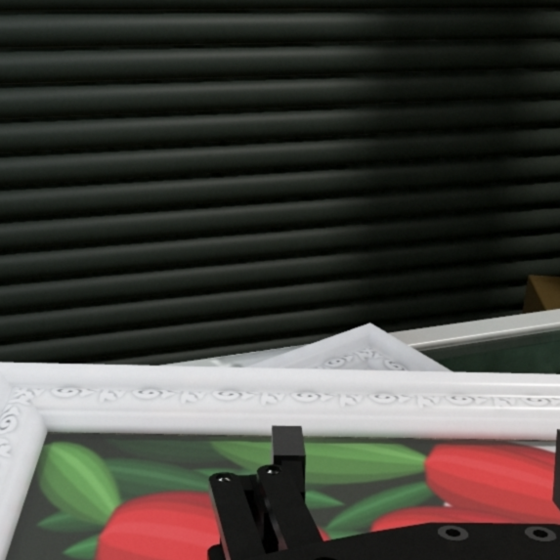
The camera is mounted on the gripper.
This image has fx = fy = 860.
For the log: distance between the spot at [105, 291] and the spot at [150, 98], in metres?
approx. 0.485 m
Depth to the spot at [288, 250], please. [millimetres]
approx. 2188 mm
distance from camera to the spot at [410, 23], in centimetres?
approx. 201.2 cm
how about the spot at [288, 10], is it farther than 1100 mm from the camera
yes
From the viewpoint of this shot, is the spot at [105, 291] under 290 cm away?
yes
